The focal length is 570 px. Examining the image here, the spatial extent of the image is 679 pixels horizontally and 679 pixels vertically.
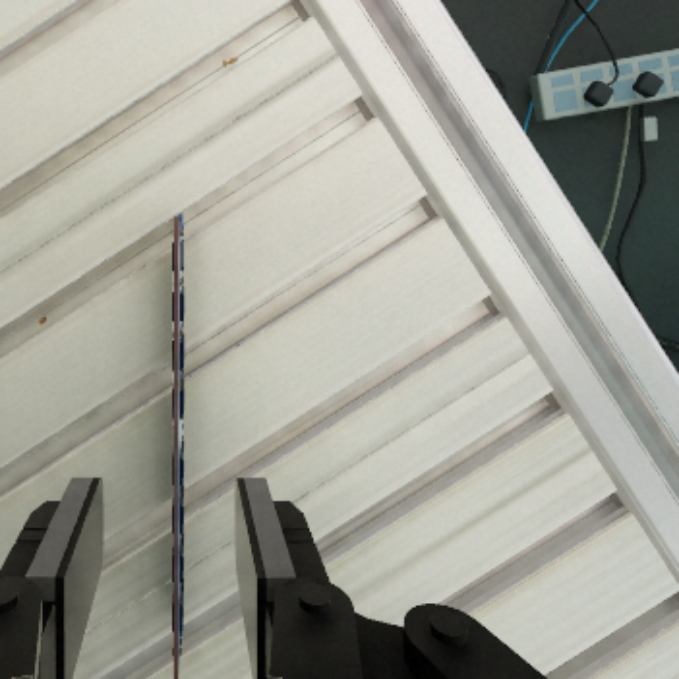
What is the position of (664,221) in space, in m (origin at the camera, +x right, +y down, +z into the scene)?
(0.533, -0.238, 1.145)

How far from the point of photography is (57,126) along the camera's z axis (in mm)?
160

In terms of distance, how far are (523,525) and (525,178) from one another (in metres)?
0.12

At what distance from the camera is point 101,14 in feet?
0.51

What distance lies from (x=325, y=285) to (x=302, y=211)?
0.03 m

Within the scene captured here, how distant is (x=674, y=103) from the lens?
43.13 inches

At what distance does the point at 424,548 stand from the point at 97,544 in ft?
0.42

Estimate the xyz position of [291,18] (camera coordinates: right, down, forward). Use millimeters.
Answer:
(-17, -114, 182)

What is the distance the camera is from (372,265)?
0.654 feet

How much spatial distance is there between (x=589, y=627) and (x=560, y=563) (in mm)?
24

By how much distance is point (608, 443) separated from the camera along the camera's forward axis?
0.24 meters

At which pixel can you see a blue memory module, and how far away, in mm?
(180,521), 182 mm

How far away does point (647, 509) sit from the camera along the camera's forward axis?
0.803 ft

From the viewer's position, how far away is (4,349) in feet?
0.61

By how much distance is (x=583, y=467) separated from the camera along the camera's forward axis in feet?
0.77
